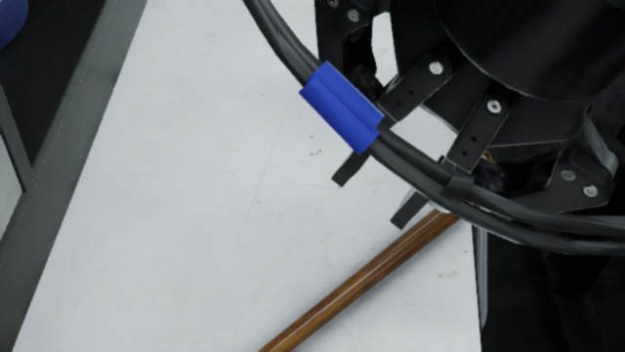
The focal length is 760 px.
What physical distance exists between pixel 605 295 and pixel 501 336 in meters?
0.240

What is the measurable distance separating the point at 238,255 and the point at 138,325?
0.238 feet

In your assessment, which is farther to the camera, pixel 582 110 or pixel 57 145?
pixel 57 145

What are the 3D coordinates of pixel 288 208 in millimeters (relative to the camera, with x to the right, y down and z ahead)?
(-15, 21, 490)

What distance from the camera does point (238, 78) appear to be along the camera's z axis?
1.849ft

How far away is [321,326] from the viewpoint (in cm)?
42.8

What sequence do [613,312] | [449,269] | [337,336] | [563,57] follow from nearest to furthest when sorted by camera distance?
[563,57] < [337,336] < [449,269] < [613,312]

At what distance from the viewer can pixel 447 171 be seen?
0.193 meters

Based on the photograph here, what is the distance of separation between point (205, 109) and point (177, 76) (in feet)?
0.130

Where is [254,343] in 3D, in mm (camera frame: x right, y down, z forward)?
(-33, 94, 429)

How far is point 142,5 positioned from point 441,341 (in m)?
0.350

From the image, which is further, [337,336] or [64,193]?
[64,193]

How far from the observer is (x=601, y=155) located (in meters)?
0.283

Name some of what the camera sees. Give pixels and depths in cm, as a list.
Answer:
- brown wooden rod [418, 230]: 46.8 cm

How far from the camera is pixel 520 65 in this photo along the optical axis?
0.233 m

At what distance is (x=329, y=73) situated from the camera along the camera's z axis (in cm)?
19.0

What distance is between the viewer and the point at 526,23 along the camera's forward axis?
222 mm

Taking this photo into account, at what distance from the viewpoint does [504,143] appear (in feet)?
0.951
